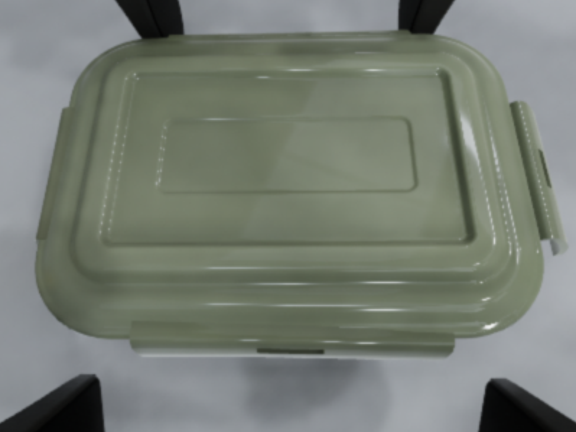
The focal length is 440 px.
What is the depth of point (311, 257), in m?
0.111
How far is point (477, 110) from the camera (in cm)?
12.8
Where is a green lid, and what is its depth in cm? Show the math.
Position in the image: (244, 152)
Opposite edges: (45, 195), (555, 195)
Size in pixels = 555 − 45 = 510 px
Physical size ≈ 14.7 cm
Distance from the camera = focal length × physical size / size in pixels = 440 × 14.7 / 510 = 12.7 cm
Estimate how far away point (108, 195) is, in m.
0.120
